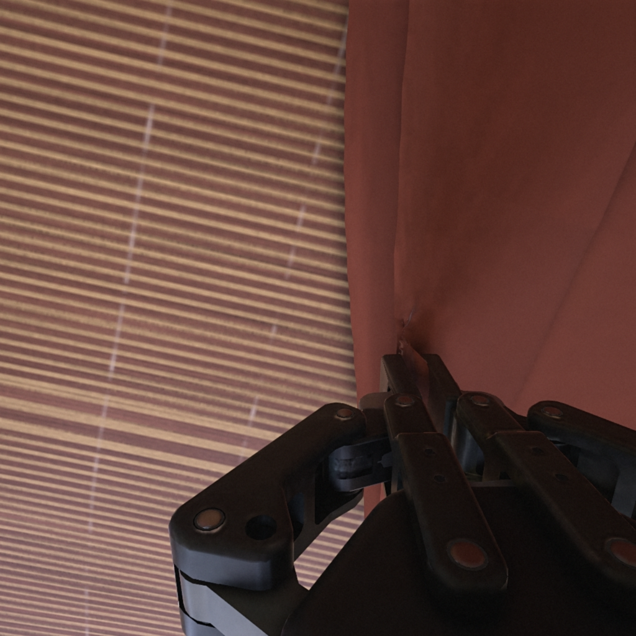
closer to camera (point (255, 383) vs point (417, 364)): Point (417, 364)
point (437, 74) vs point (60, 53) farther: Point (60, 53)
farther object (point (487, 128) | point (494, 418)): Point (487, 128)
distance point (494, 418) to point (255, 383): 15.8 cm
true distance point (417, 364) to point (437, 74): 9.3 cm
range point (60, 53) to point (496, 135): 20.5 cm
